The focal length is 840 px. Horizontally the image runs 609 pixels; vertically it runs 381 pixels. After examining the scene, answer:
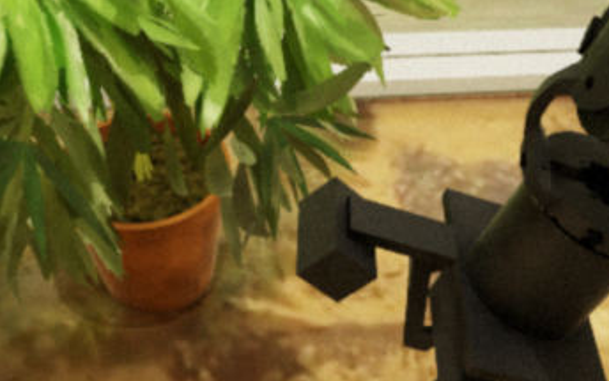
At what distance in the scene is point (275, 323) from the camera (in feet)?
3.532

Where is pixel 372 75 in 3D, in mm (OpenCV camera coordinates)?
(115, -193, 1408)

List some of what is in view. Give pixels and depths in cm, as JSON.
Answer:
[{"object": "potted palm plant", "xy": [98, 15], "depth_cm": 48.3}]

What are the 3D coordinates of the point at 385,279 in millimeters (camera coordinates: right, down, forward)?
(110, 120, 1132)

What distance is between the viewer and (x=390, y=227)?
1.110 feet

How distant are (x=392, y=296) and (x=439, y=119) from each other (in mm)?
391

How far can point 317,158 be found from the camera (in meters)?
0.716

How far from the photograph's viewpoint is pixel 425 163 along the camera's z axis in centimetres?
130.2

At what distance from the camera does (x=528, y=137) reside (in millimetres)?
317

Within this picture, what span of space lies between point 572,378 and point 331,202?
0.122 m

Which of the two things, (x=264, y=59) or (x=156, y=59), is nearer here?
(x=156, y=59)

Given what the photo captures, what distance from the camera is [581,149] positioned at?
0.336m

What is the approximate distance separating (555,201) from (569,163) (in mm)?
26

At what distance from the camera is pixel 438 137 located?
4.426ft

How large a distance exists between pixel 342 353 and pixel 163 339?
0.226 meters

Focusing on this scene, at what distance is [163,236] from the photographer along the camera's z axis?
3.112 ft
